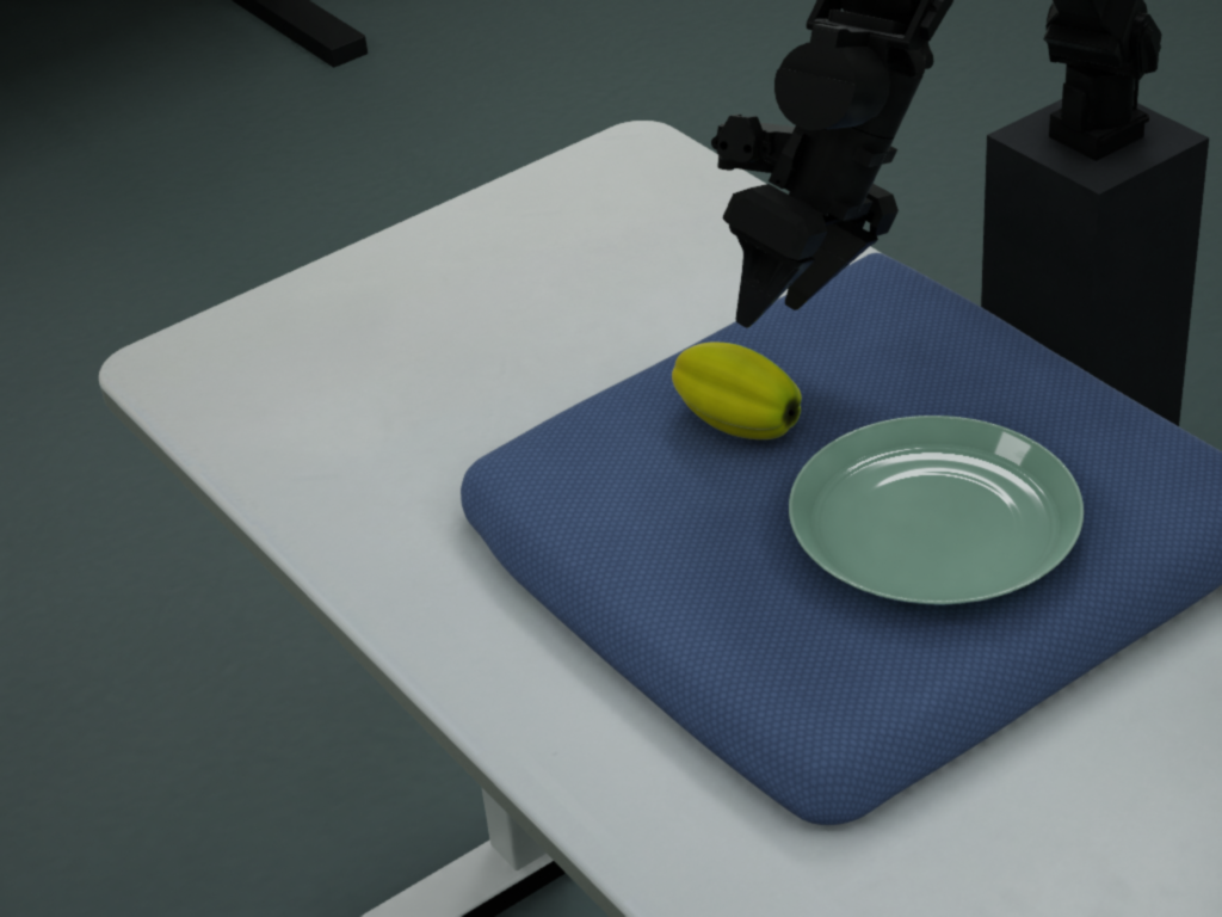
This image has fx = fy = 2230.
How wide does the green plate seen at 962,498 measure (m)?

0.2m.

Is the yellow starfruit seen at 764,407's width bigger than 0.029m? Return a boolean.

True

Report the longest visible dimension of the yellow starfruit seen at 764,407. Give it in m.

0.1m.

